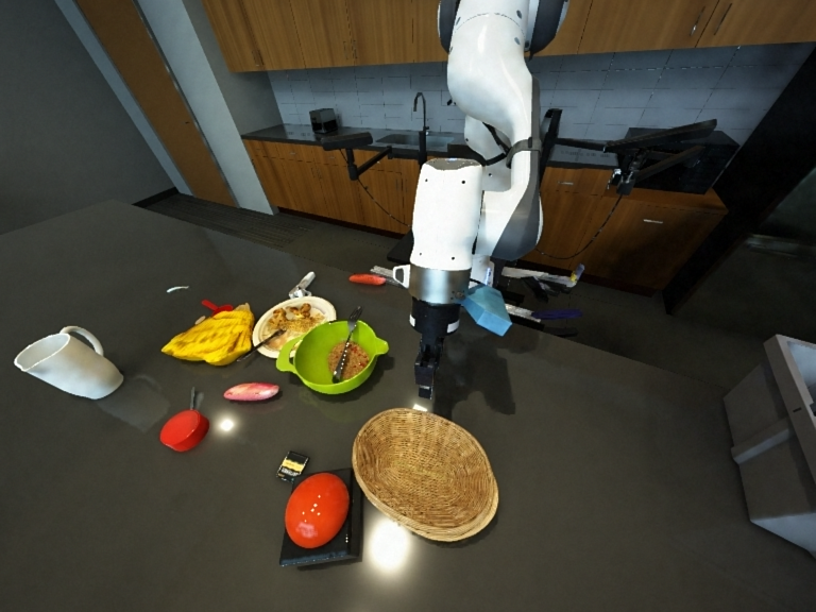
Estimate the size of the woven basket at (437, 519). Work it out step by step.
Real size ≈ 22.8 cm
Edges: (356, 436), (491, 504)
Size in pixels = √((491 − 356)² + (504 − 436)²) = 151 px
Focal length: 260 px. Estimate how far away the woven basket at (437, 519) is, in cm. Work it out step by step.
Depth = focal length × real size / size in pixels = 260 × 22.8 / 151 = 39.3 cm
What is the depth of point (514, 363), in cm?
63.0
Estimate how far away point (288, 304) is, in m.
0.802
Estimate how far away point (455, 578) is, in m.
0.379
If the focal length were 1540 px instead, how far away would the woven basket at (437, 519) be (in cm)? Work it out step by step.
Depth = focal length × real size / size in pixels = 1540 × 22.8 / 151 = 232.5 cm
